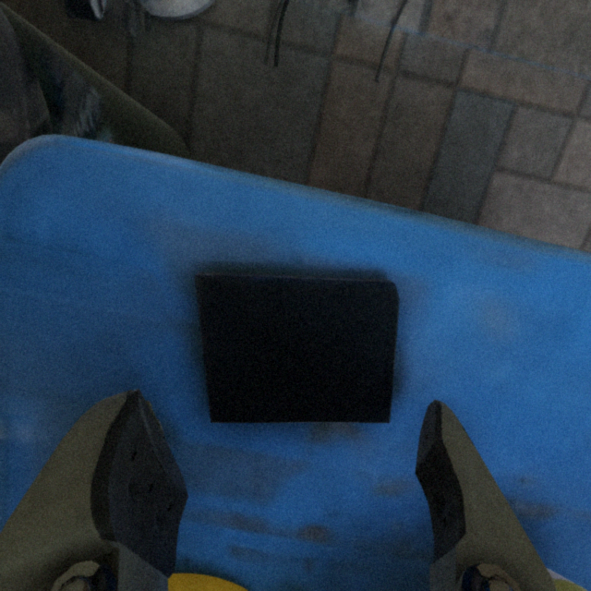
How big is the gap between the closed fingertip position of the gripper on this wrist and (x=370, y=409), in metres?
0.027

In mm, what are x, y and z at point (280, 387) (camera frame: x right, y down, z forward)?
(-5, 31, 106)

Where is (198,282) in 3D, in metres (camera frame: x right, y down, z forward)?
(-0.030, -0.004, 0.096)

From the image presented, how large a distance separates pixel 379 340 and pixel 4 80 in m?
0.276

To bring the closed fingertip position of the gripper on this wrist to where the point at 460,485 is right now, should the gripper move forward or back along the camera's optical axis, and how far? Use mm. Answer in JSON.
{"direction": "back", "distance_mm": 32}

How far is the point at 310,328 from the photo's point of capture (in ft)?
0.331

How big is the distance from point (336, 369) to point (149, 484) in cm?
6.3

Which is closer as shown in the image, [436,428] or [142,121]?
[436,428]

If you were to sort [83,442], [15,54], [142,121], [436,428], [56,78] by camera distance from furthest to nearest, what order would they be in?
1. [142,121]
2. [56,78]
3. [15,54]
4. [436,428]
5. [83,442]

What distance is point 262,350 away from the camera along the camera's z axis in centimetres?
10.2

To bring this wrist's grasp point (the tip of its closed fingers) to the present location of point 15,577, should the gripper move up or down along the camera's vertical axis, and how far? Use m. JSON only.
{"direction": "down", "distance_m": 0.017}

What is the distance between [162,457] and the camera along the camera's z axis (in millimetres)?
93

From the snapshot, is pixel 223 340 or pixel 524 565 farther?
pixel 223 340

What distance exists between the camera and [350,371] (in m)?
0.105

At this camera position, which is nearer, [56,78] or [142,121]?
[56,78]

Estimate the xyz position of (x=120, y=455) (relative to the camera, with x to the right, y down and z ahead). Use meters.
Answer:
(-0.037, 0.034, 0.066)

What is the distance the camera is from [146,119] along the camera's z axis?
41.0cm

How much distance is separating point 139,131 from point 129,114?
1.9cm

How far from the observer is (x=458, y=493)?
0.075 metres

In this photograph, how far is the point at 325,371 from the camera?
10.5 cm

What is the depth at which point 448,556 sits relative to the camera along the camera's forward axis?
0.070 metres

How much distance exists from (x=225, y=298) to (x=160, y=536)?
70 millimetres

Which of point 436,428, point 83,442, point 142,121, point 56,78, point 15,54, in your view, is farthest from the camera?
point 142,121

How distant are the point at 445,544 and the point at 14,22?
381 millimetres

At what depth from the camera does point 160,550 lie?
0.086 meters

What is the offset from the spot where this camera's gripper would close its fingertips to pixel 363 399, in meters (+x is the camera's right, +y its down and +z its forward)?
(0.023, 0.004, 0.000)

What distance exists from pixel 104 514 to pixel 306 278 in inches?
2.86
